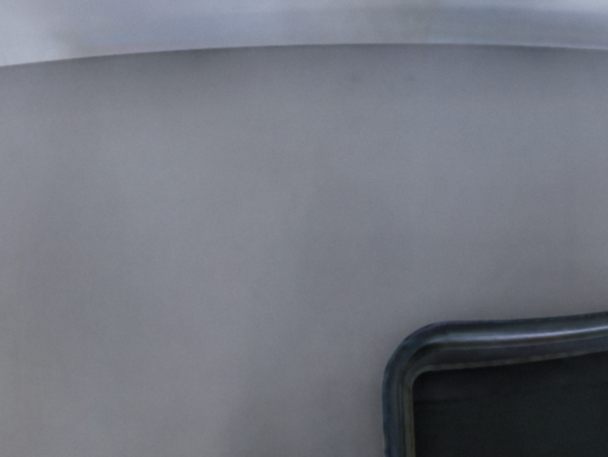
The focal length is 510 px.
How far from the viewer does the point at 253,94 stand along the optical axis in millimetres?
267

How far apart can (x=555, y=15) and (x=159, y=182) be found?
0.234 meters

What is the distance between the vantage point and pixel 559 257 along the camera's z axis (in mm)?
230

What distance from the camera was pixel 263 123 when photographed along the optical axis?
261 mm

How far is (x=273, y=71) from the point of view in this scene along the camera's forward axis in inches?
10.64

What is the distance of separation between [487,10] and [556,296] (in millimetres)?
155

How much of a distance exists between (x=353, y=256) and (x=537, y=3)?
0.546ft

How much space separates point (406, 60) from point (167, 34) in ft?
0.450

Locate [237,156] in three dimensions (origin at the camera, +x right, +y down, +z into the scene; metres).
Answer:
(-0.034, -0.036, 0.256)

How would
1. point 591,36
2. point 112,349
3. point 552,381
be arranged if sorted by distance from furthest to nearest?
point 591,36
point 112,349
point 552,381

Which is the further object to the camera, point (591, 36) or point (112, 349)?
point (591, 36)

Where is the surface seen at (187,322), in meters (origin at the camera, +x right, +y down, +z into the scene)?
(-0.055, 0.045, 0.233)

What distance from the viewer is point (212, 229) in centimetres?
24.5

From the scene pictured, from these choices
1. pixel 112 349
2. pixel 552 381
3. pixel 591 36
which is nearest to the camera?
pixel 552 381

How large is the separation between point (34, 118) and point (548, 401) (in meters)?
0.313

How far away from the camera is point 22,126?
0.270 meters

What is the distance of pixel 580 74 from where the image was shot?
26.1cm

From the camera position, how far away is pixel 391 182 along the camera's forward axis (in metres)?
0.247

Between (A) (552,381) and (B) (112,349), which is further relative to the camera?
(B) (112,349)

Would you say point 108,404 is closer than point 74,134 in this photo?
Yes

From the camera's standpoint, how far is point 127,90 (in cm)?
27.2

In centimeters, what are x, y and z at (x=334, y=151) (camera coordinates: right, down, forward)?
(1.5, -3.9, 25.4)

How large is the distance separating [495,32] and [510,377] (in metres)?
0.188
